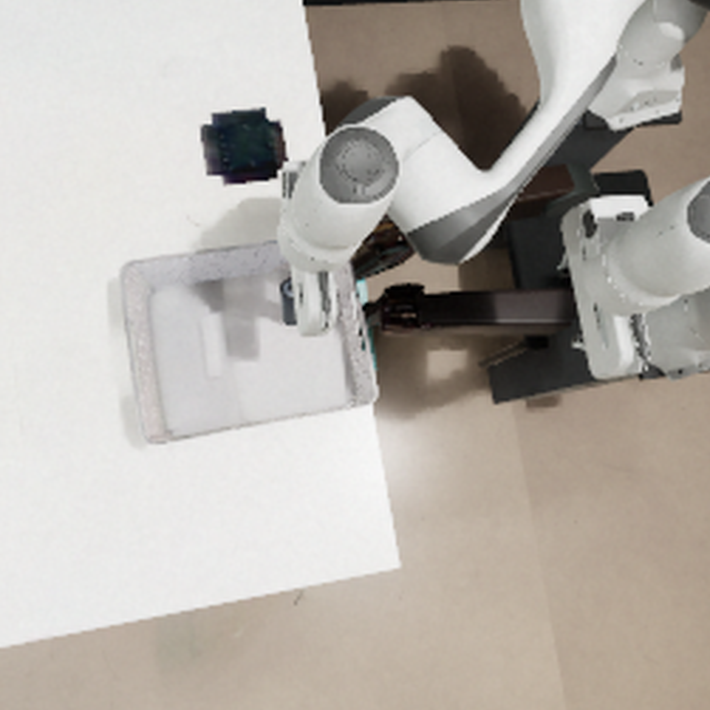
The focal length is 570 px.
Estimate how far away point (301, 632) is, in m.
1.605
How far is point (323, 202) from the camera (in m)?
0.495
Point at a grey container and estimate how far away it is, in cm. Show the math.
Position in the image: (188, 309)
Edges: (228, 246), (261, 423)
Span in the image = √((261 - 228)² + (423 - 246)²) = 180 px
True span ≈ 29.7 cm
Depth = focal length × true span / span in the image = 570 × 29.7 / 180 = 94.0 cm
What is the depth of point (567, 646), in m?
1.664
